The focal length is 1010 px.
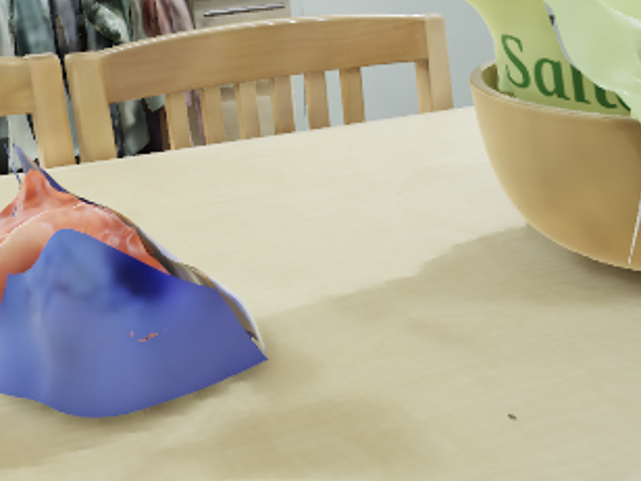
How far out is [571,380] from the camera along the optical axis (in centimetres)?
56.3

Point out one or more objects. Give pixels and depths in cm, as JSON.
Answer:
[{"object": "packet", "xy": [107, 336], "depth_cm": 53.0}, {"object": "wooden chair", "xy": [377, 38], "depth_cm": 121.9}]

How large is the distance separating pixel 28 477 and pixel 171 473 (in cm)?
7.0

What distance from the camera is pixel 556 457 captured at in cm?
49.0

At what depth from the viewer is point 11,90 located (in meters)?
1.021

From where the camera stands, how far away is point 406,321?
2.108ft

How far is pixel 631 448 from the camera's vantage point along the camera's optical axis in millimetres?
495

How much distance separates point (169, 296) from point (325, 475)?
131mm

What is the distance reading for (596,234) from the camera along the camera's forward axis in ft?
2.134

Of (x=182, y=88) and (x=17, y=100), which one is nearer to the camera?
(x=17, y=100)

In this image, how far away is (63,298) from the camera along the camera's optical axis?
20.76 inches

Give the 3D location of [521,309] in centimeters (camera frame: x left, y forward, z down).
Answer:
(-12.9, 65.6, 4.4)

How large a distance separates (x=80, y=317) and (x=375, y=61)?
2.508 ft

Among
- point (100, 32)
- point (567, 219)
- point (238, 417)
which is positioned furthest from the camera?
point (100, 32)

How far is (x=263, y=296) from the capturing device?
0.688m

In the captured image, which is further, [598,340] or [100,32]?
[100,32]

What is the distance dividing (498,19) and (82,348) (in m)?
0.361

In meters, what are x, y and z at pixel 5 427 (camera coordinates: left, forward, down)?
(0.167, 0.530, 0.099)
